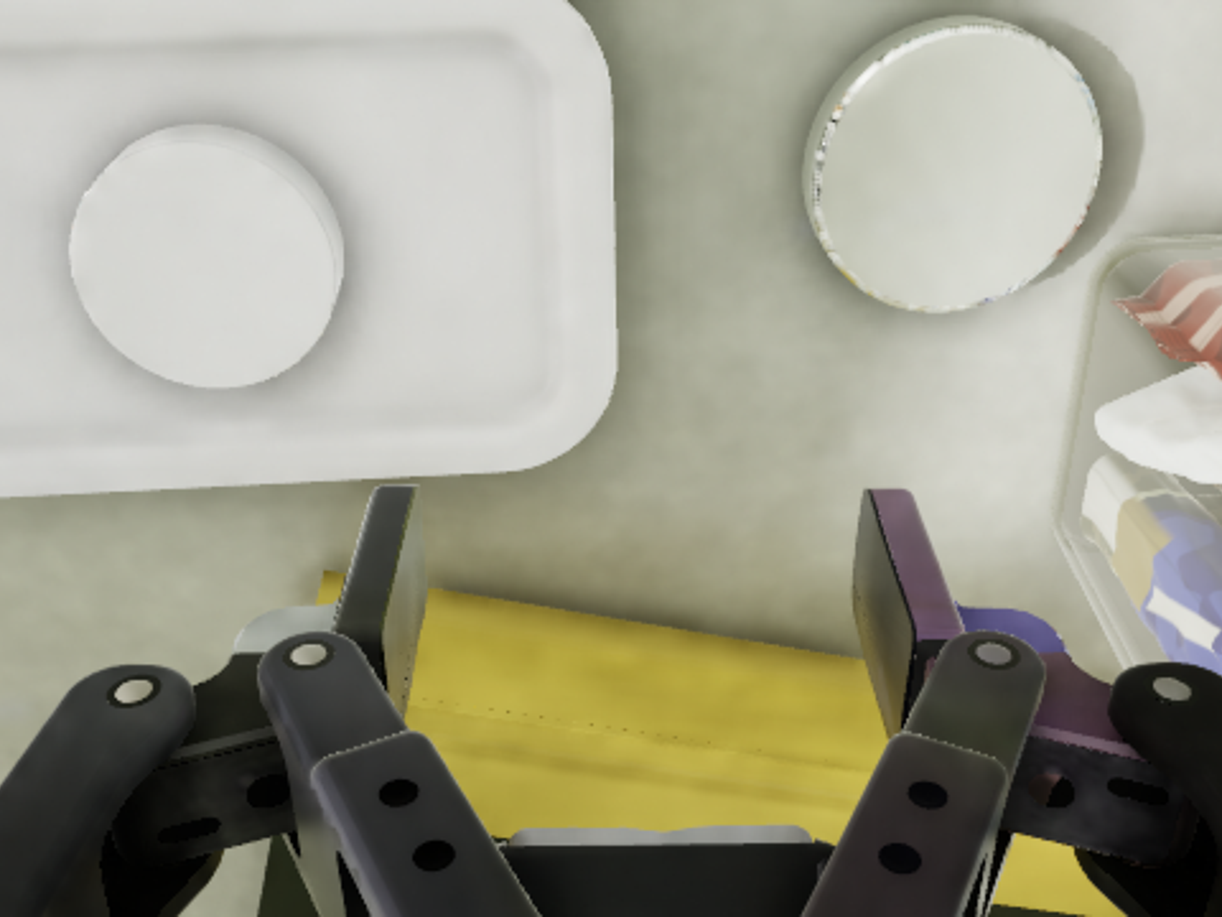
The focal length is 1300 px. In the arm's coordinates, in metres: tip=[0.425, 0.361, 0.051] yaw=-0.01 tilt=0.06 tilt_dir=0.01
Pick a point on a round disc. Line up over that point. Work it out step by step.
Round disc: at (935, 166)
Where the gripper would land: (605, 317)
Offset right in the image ≈ 0.074 m
Offset up in the image ≈ 0.025 m
Image right, in the arm's axes = (cos(yaw), sin(yaw)) = (cos(-0.01), sin(-0.01)) = (1.000, -0.010)
Image up, in the arm's axes = (-sin(yaw), cos(yaw)) = (0.010, 1.000)
Move = offset right * image right + offset up * image up = 0.074 * (1.000, -0.010) + 0.025 * (0.010, 1.000) = (0.074, 0.024) m
Target = tip + move = (0.425, 0.361) + (0.074, 0.024) = (0.499, 0.385) m
Length of the move = sqrt(0.074^2 + 0.024^2) = 0.078 m
Lined up before the move (within 0.02 m)? 0.078 >= 0.02, so no
